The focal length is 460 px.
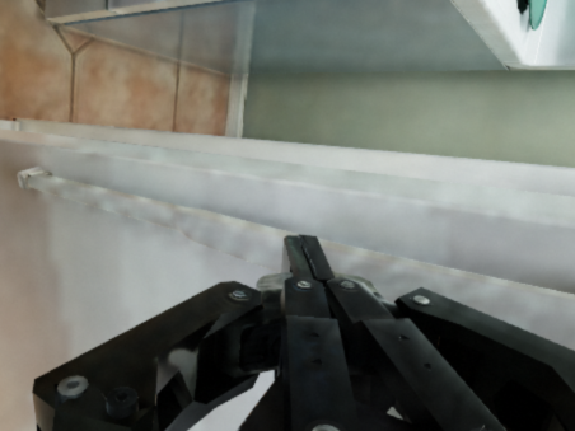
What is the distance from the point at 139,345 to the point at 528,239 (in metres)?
0.19

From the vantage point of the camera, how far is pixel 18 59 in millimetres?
953

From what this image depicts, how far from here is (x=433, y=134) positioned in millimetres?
1235

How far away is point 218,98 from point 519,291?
4.665 ft

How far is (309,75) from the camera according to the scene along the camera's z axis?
1414 mm

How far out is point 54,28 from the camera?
1.01 metres

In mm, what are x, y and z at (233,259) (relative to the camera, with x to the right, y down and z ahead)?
(-41, 33, 337)

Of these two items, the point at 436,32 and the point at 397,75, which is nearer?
the point at 436,32

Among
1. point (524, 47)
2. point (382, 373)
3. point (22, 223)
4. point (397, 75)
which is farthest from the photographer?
point (397, 75)

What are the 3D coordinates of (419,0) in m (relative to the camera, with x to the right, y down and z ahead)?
(0.182, -0.303, 0.681)

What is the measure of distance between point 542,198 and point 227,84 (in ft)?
4.62

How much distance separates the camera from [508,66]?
105.3 cm

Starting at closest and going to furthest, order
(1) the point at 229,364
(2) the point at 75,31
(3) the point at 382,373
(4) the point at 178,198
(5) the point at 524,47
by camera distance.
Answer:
(3) the point at 382,373
(1) the point at 229,364
(4) the point at 178,198
(5) the point at 524,47
(2) the point at 75,31

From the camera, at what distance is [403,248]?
260mm

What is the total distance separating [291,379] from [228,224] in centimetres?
20.7

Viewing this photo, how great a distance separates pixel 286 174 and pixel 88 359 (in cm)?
22.3

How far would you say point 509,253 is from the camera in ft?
0.76

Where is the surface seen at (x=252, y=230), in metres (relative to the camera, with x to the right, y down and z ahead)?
(-0.022, 0.009, 0.272)

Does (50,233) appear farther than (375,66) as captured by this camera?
No

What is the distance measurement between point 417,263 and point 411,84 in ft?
3.71

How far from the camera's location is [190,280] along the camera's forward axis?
0.37 meters

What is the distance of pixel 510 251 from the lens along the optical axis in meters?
0.23

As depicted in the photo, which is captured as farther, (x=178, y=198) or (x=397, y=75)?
(x=397, y=75)
